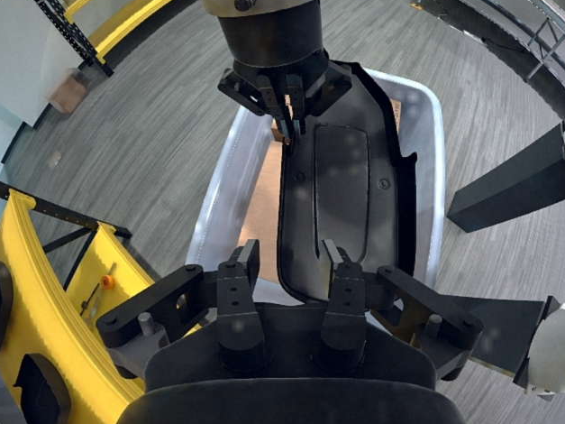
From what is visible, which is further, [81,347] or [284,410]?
[81,347]

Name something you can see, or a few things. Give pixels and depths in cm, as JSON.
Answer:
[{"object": "small carton", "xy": [57, 96], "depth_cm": 106.0}]

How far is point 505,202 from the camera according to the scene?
22.59 inches

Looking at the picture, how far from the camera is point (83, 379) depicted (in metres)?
0.256

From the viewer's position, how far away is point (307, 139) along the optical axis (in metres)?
0.291

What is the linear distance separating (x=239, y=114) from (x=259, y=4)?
0.403 metres

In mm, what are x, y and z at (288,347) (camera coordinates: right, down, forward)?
(2, 39, 63)

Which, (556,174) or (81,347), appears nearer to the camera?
(81,347)

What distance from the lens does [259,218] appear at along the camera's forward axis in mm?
513

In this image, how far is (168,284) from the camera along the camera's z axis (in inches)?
3.63

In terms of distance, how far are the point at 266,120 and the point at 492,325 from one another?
0.722 metres

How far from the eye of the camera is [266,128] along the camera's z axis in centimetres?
61.0

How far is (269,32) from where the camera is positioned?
126 millimetres

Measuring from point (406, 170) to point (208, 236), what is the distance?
1.134 feet

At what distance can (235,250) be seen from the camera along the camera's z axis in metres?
0.144

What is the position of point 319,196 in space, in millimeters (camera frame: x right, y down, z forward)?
(42, -18, 274)

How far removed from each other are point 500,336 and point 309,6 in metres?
0.589

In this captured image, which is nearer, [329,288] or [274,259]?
[329,288]
